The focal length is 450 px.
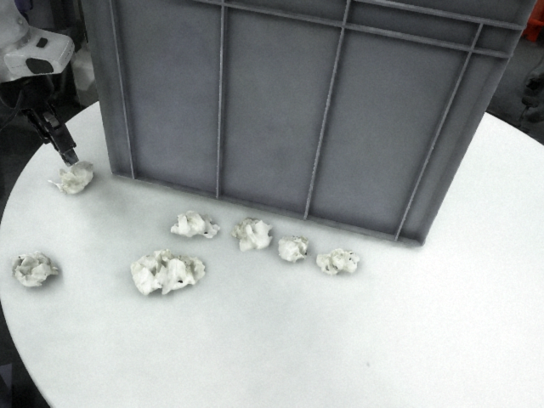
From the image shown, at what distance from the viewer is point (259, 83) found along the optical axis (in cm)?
67.2

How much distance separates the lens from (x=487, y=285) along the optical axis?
739 mm

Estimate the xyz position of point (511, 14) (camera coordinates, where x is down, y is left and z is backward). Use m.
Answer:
(-0.227, -0.287, -0.536)

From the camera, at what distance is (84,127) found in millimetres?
965

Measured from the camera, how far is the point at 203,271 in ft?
2.278

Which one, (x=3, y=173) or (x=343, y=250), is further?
(x=3, y=173)

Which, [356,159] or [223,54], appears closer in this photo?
[223,54]

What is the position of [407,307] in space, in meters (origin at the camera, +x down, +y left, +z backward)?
(0.159, -0.208, -0.687)

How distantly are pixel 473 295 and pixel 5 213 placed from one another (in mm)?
777

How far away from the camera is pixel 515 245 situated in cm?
82.1

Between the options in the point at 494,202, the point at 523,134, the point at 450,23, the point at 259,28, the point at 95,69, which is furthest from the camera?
the point at 523,134

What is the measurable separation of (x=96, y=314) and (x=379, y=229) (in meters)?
0.476

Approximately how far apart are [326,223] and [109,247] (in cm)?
36.6

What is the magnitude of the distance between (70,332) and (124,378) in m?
0.103

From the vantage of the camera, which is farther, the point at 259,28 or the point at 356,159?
the point at 356,159

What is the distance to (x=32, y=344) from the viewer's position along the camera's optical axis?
22.83 inches

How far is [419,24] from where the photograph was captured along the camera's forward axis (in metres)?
0.567

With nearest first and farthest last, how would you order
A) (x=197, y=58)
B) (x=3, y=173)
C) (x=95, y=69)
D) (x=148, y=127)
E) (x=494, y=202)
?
(x=197, y=58), (x=95, y=69), (x=148, y=127), (x=494, y=202), (x=3, y=173)

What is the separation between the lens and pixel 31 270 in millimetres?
637

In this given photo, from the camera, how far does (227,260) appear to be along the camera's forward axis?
2.367 ft

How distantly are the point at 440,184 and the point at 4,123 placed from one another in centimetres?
63.6

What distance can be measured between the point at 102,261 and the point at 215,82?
1.067 ft

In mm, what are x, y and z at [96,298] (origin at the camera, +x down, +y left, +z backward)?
(135, 249, -642)
